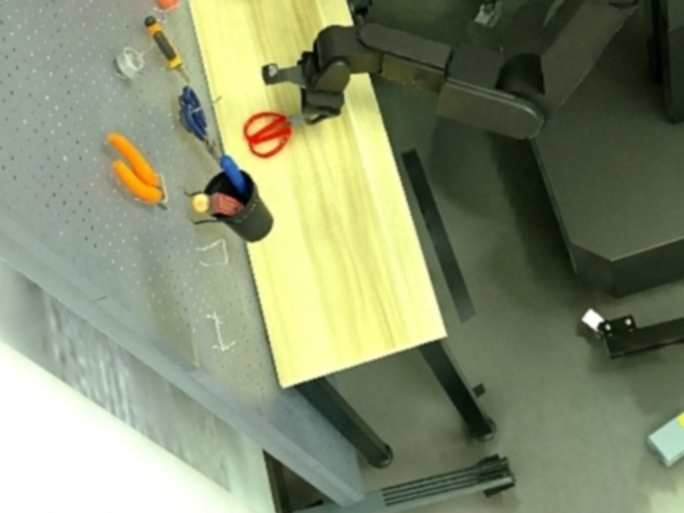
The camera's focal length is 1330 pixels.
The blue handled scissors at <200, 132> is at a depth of 2.08 m.
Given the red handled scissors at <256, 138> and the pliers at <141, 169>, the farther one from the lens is the red handled scissors.
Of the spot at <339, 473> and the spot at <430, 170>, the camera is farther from the spot at <430, 170>.
